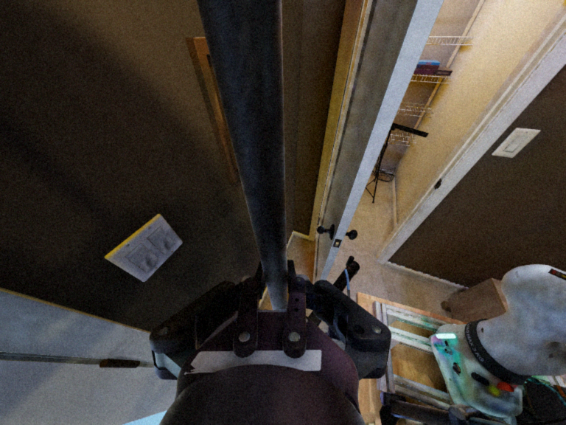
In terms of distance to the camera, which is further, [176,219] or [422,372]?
[422,372]

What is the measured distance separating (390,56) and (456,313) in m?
1.70

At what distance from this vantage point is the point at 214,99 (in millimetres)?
388

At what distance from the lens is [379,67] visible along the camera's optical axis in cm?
42.0

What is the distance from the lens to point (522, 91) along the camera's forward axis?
617 mm

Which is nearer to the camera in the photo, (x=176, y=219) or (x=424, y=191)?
(x=176, y=219)

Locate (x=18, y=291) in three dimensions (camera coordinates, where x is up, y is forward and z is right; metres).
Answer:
(-0.103, 0.218, -0.343)

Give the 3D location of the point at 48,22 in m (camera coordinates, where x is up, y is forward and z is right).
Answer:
(0.210, 0.186, -0.260)

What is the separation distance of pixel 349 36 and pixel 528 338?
1065 millimetres

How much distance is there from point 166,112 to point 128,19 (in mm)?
118

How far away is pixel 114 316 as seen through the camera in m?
0.34

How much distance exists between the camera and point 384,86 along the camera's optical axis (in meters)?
0.34

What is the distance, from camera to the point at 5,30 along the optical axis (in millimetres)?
166

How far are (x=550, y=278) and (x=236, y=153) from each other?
0.59 meters

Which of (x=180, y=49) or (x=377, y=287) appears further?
(x=377, y=287)

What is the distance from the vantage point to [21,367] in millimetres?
239

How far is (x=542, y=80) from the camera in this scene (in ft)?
1.91
